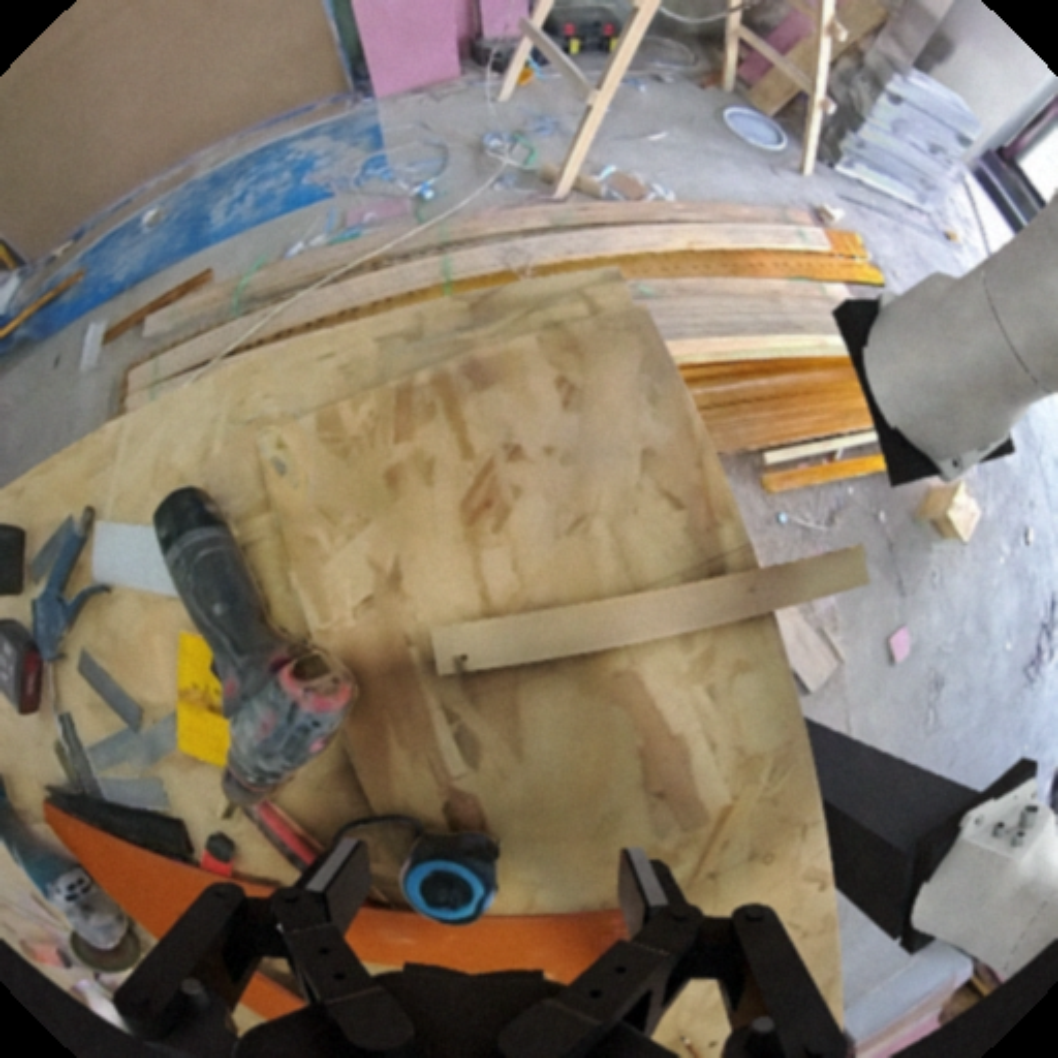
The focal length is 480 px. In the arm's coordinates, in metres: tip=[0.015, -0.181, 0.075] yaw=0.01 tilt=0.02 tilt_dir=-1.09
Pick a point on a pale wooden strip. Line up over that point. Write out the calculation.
Pale wooden strip: pixel (546, 635)
Going straight down, the gripper lands at: (507, 731)
Gap right in the picture ≈ 0.025 m
Gap up in the picture ≈ 0.067 m
Picture right, in the arm's axes = (cos(yaw), sin(yaw)) = (cos(0.01), sin(0.01)) = (1.000, 0.010)
Picture up, in the arm's axes = (-sin(yaw), cos(yaw)) = (-0.010, 1.000)
Move = gap right × picture right + gap up × picture up = 0.025 × (1.000, 0.010) + 0.067 × (-0.010, 1.000) = (0.024, 0.067) m
Goal = tip + move = (0.015, -0.181) + (0.024, 0.067) = (0.039, -0.114) m
Distance to move = √(0.024² + 0.067²) = 0.071 m
Already lined up (within 0.02 m)? 0.071 ≥ 0.02, so no
